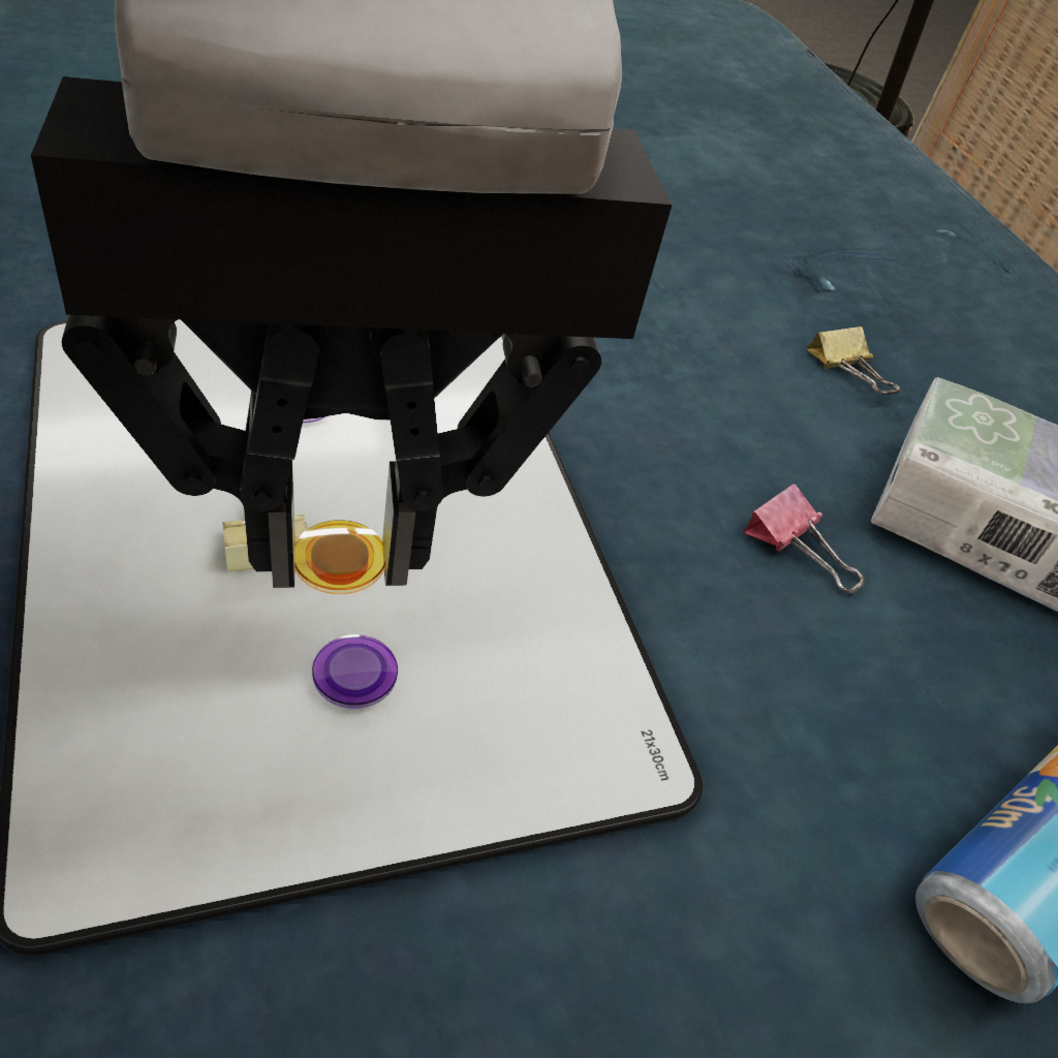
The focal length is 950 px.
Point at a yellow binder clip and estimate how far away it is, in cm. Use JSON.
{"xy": [839, 343], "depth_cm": 54.1}
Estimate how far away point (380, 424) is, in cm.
43.9
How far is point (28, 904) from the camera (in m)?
0.273
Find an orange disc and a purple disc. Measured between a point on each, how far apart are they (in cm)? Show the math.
Orange disc: pixel (352, 564), depth: about 30.5 cm
Purple disc: pixel (367, 675), depth: about 33.7 cm
Gap across the image: about 4.0 cm
Depth gap = 33.7 - 30.5 = 3.2 cm
Total distance = sqrt(gap across the image^2 + depth gap^2) = sqrt(4.0^2 + 3.2^2) = 5.1 cm
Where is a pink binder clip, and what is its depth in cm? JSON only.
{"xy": [787, 510], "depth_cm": 43.2}
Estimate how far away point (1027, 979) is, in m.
0.280
